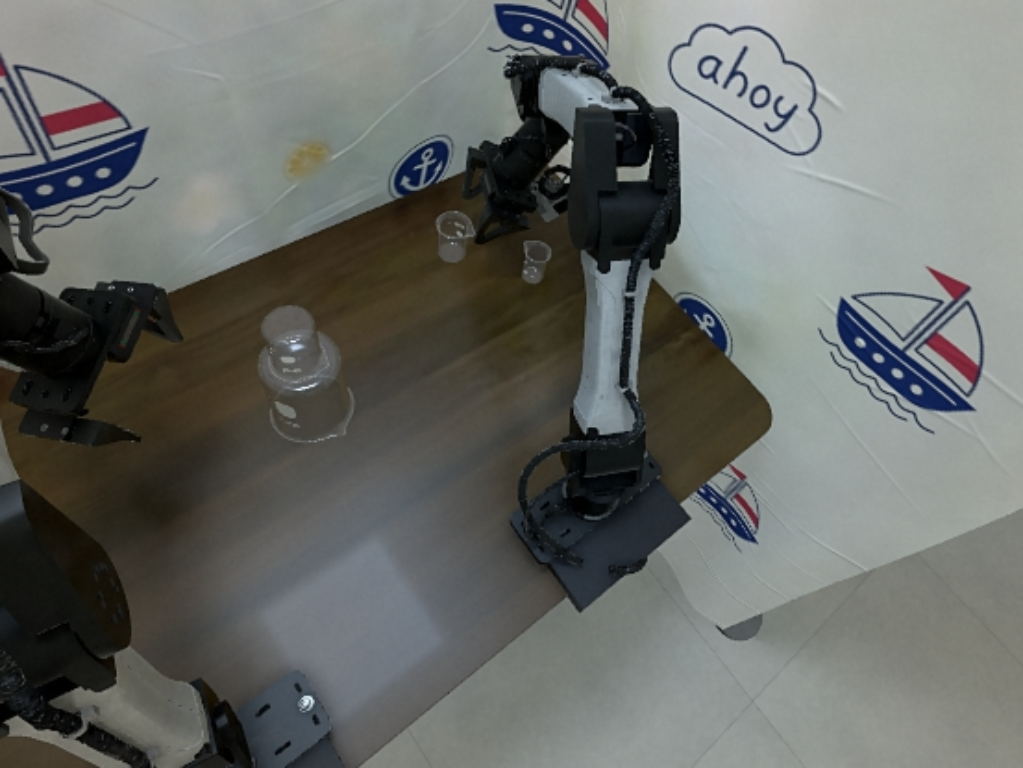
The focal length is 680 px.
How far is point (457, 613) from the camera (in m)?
0.76
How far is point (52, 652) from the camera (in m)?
0.34
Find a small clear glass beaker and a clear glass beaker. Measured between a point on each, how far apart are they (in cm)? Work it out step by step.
Small clear glass beaker: at (450, 239), depth: about 96.0 cm
Clear glass beaker: at (296, 346), depth: about 68.4 cm
Offset across the image: about 18.3 cm
Depth offset = 96.0 - 68.4 = 27.6 cm
Total distance = sqrt(offset across the image^2 + depth offset^2) = sqrt(18.3^2 + 27.6^2) = 33.1 cm
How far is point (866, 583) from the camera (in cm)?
166.5
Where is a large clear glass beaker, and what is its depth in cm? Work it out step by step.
Position in the image: (320, 413)
Opposite edges: (268, 399), (345, 379)
Apparent size = sqrt((345 - 268)^2 + (399 - 379)^2) = 80 px
Actual size: about 8.4 cm
Depth = focal length * actual size / apparent size = 680 * 8.4 / 80 = 71.4 cm
